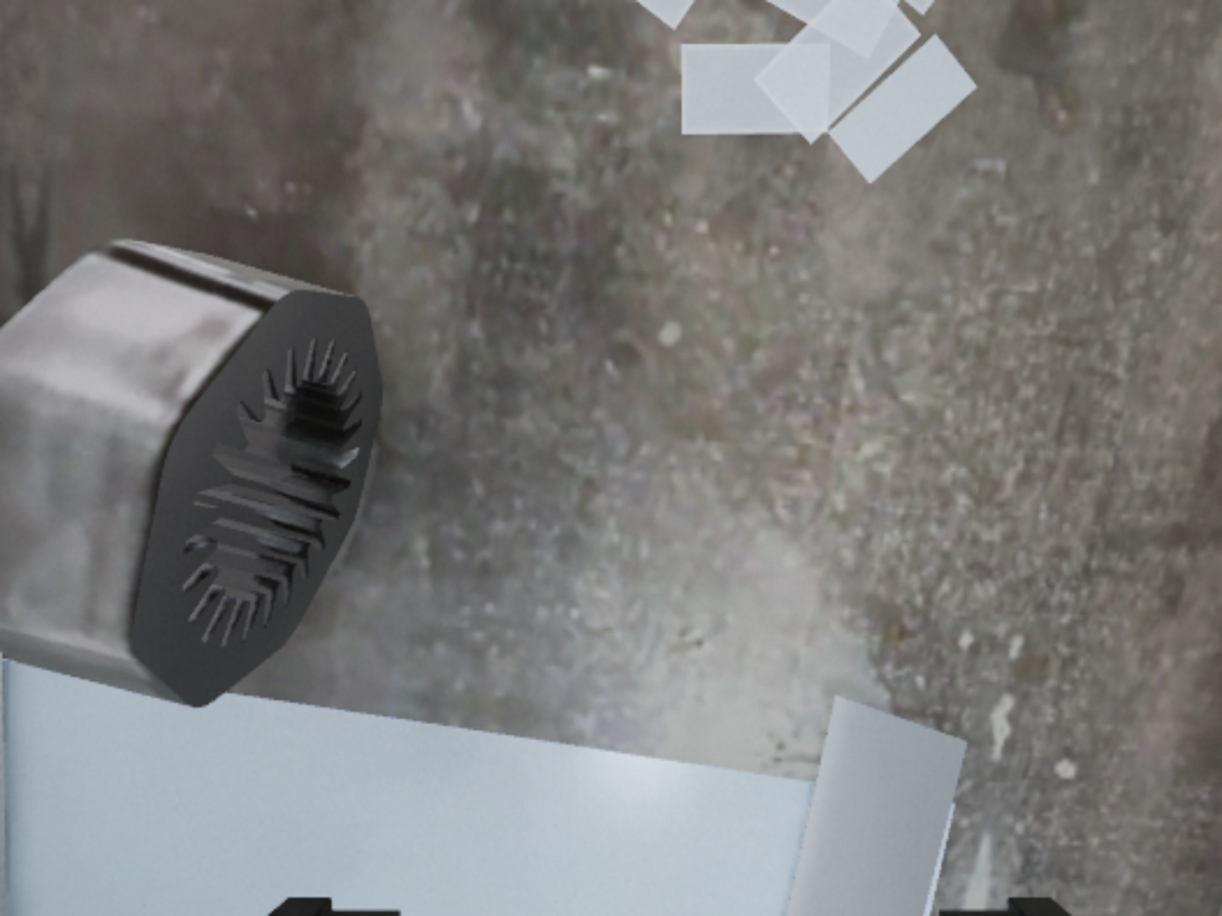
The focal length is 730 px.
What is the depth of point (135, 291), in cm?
14.1
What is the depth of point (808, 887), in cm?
24.0
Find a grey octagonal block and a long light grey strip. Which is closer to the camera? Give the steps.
Grey octagonal block: pixel (184, 346), depth ≈ 13.6 cm
Long light grey strip: pixel (868, 893), depth ≈ 24.0 cm
Compare the depths: 13.6 < 24.0
Answer: grey octagonal block
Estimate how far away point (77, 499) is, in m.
0.126
